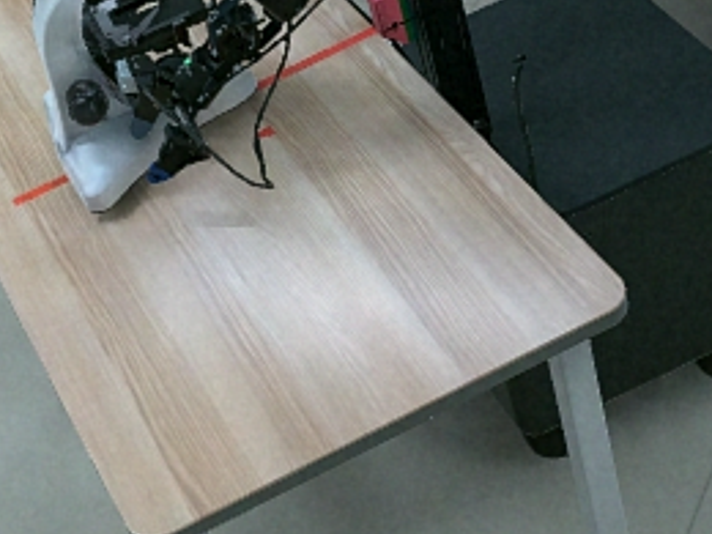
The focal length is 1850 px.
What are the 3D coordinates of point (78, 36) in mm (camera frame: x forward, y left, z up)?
(2303, 346, 287)

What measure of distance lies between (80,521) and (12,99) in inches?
29.34

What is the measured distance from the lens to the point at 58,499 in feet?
9.89

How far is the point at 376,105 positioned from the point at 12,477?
3.511 ft

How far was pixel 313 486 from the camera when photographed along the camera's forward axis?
2.91 meters

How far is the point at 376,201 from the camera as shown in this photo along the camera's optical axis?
88.50 inches

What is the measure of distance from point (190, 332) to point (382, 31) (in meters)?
0.60

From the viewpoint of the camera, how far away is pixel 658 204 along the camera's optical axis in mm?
2585

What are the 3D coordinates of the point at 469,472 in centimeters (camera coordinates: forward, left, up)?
(286.6, -17.3, -31.5)

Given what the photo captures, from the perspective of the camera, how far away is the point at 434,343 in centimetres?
204.3

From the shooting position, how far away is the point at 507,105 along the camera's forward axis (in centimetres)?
270.2

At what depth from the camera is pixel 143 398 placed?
2081mm

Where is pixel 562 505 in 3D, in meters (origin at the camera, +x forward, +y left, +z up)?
(2.778, -0.304, -0.353)

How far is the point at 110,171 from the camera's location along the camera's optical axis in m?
2.34

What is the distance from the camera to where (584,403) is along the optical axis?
85.58 inches

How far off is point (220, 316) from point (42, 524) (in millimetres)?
966
